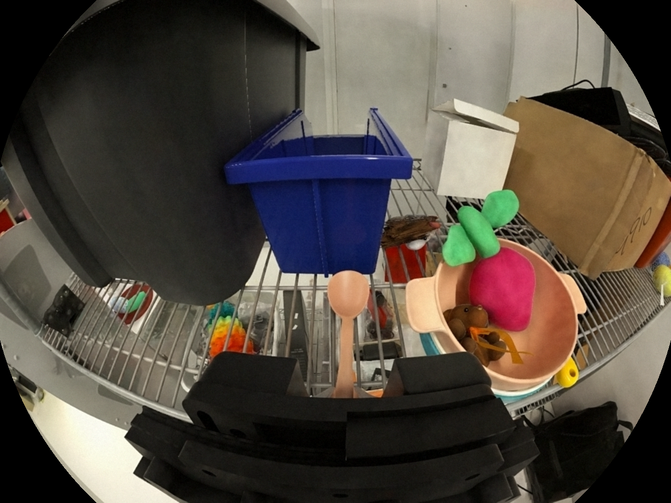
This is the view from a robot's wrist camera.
[request] The white cardboard box at pixel (x=461, y=148): nearer than 180 millimetres to the end effector's fingertips? Answer yes or no.
[reply] No
[request] how far do my fingers have to go to hit the magenta plush beet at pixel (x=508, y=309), each way
Answer in a sentence.
[reply] The end effector reaches the magenta plush beet with its fingertips after moving 118 millimetres to the right, 49 millimetres up and 17 millimetres forward.
[request] Sideways move to line up with the blue plastic bin at pixel (x=297, y=174), please. Answer in a sentence.
[reply] Laterally, the blue plastic bin at pixel (x=297, y=174) lies away from the gripper tips by 33 millimetres to the left.
[request] The small dark circuit board at pixel (x=68, y=299) sideways from the fingers: how far? Answer in a sentence.
[reply] Taken left-right from the claw, the small dark circuit board at pixel (x=68, y=299) is located 384 millimetres to the left.
